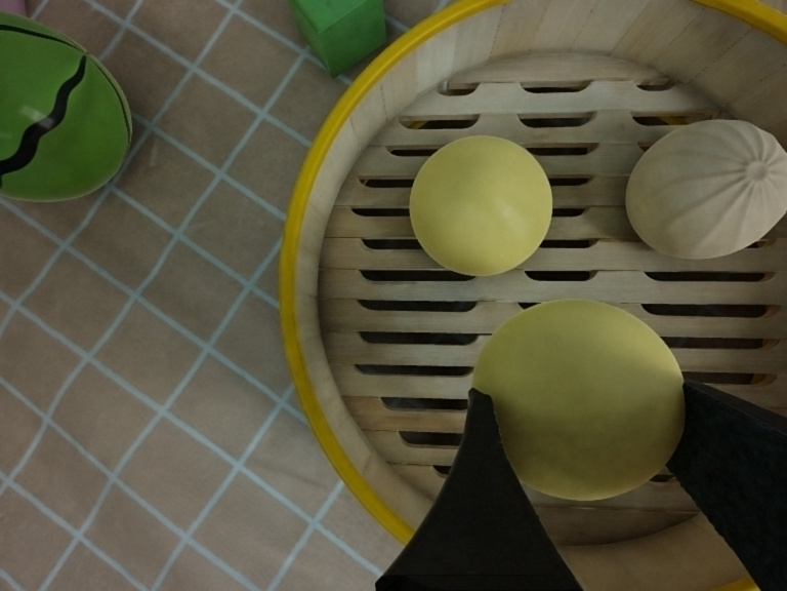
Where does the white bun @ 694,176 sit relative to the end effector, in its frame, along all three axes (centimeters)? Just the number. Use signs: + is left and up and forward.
-4.8, 6.2, 4.2
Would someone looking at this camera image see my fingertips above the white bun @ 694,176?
no
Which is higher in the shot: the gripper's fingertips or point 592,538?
the gripper's fingertips
